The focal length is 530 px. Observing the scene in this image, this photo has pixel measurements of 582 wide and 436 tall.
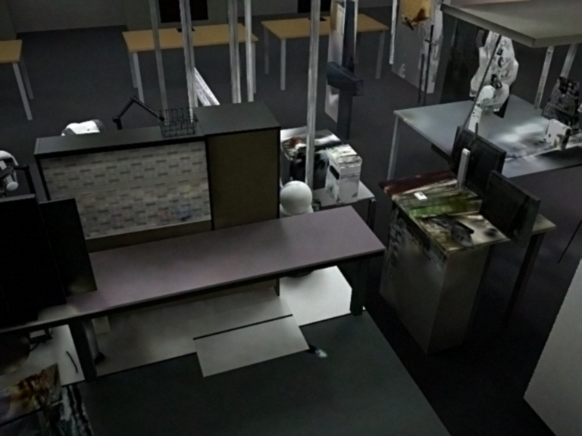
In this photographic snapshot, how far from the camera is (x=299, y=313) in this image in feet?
8.195

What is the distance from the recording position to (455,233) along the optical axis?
3.001 meters

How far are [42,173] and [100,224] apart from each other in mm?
297

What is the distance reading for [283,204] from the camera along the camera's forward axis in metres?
2.530

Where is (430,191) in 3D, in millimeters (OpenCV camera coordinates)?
(917, -172, 3481)

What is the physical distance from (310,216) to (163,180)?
653 millimetres

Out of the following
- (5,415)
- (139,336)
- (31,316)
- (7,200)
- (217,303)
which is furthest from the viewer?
(217,303)

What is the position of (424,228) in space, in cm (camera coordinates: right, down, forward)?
(79.0, 6.5, 313.3)

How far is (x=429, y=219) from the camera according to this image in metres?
3.190

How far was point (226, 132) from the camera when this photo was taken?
2.032m

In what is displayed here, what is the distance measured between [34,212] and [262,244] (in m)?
0.864

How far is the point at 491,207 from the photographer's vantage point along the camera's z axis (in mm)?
3120

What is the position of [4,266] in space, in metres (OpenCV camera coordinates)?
(-0.906, 0.154, 1.677)

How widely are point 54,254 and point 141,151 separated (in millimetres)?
481

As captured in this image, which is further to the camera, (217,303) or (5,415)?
(217,303)

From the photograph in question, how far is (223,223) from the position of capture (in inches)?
89.10

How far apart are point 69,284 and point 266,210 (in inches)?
33.09

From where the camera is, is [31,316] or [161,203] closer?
[31,316]

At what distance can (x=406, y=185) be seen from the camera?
11.604ft

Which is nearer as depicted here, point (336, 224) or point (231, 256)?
point (231, 256)

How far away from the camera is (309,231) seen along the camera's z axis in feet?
7.329

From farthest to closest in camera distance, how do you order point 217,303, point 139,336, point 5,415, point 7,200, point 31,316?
point 217,303 → point 139,336 → point 5,415 → point 31,316 → point 7,200

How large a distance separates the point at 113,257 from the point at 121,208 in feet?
0.637
